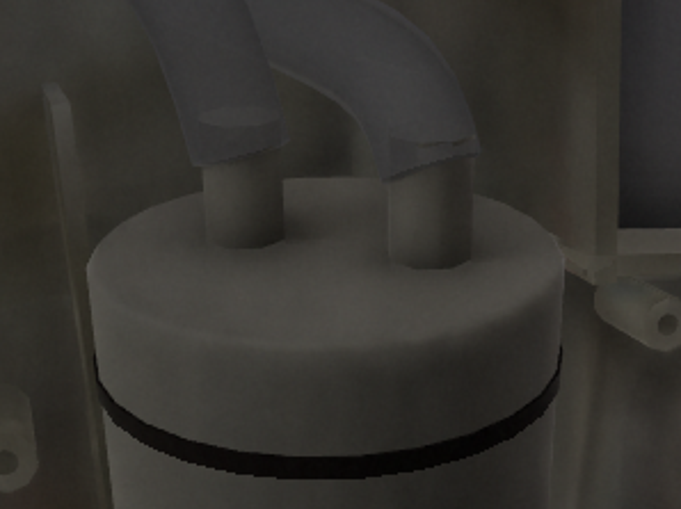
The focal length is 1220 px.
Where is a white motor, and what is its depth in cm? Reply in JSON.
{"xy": [398, 380], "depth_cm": 5.9}
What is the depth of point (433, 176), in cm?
6.4
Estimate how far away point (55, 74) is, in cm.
10.6
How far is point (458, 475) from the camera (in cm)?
6.3
